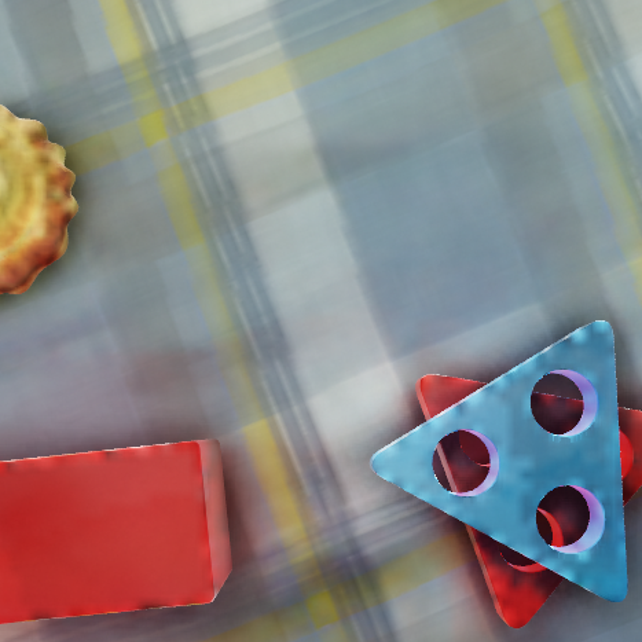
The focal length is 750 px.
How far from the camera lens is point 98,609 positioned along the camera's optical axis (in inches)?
4.92

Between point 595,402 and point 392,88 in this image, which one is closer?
point 595,402

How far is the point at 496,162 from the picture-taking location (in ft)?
0.543

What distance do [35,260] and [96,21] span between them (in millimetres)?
56

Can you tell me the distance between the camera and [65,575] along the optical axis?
0.413 ft

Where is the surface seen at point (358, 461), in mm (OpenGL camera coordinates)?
(8, -29, -156)

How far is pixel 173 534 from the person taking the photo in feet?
0.416

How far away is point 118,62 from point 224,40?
24mm

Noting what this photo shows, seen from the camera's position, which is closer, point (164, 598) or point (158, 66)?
point (164, 598)

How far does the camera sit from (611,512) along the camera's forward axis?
140 mm

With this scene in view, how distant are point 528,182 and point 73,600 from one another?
12.3cm

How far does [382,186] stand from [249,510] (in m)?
0.075

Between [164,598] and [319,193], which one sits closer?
[164,598]

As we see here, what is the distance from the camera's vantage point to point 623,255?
0.163 metres

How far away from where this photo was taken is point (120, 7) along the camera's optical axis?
0.560 feet

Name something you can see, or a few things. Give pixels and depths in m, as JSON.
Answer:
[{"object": "blue triangle block", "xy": [512, 421], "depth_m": 0.142}]

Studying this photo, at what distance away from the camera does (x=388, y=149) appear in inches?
6.55

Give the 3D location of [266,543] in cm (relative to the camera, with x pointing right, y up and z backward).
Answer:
(-1.2, -4.7, -15.4)
